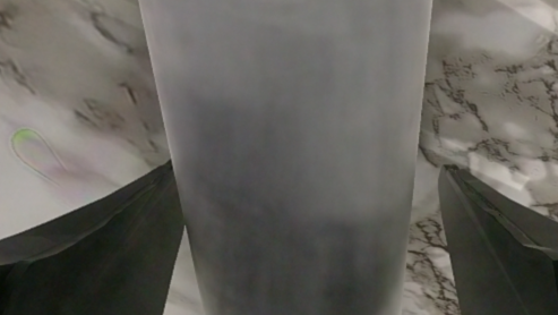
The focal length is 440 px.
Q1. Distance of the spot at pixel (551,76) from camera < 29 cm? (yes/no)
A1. Yes

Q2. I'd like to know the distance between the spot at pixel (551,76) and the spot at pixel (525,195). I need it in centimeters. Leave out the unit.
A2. 5.2

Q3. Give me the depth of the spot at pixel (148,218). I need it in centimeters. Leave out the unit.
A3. 12.3

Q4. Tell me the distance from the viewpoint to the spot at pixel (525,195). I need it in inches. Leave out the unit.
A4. 6.5

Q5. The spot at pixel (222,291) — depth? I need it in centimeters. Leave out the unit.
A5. 11.7

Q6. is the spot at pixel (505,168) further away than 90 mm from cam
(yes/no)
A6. Yes

